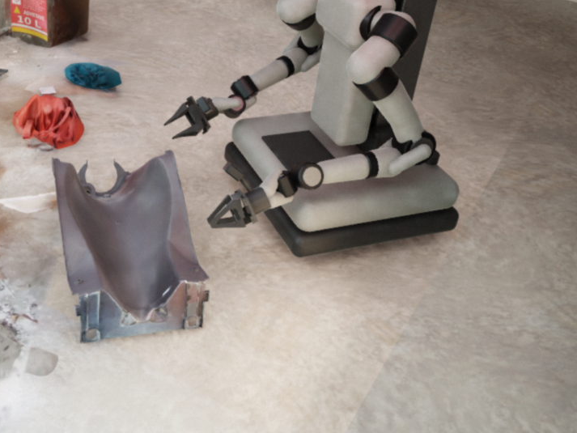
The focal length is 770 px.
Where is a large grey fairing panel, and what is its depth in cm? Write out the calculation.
Position in the image: (150, 272)
Edges: (63, 251), (190, 234)
Span in pixels = sqrt((190 - 63)^2 + (251 - 234)^2) = 128 px
Real span: about 30.6 cm
Distance = focal length * real span / span in pixels = 770 * 30.6 / 128 = 184.1 cm
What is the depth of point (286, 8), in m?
2.007
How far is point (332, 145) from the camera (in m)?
2.110
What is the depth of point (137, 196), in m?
1.987
